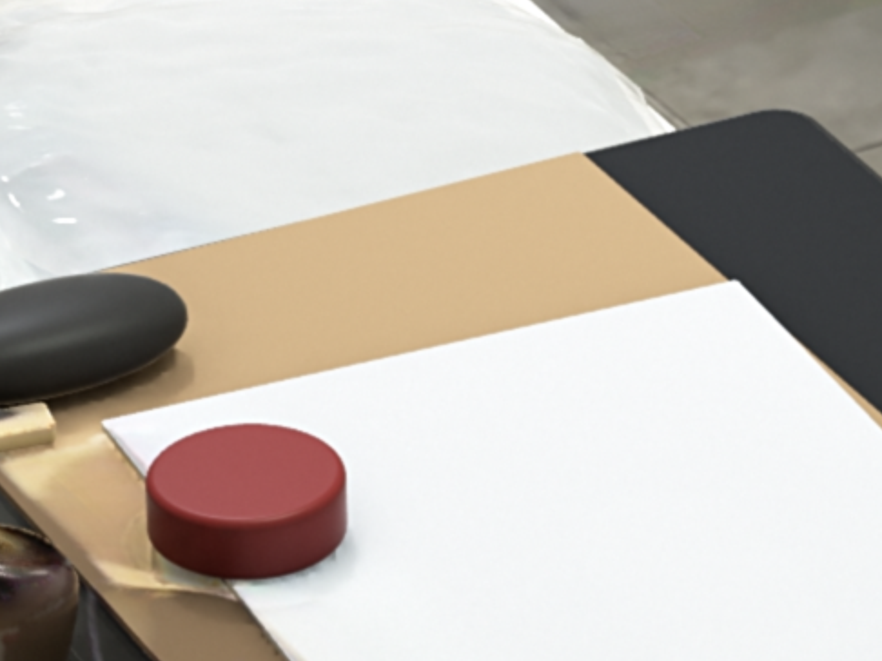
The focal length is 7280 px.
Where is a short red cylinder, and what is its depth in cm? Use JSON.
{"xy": [293, 496], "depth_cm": 209.3}
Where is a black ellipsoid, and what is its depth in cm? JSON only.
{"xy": [91, 315], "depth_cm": 218.6}
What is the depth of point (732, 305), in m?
2.24
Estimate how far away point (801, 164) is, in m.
2.33
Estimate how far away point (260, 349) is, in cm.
222.0
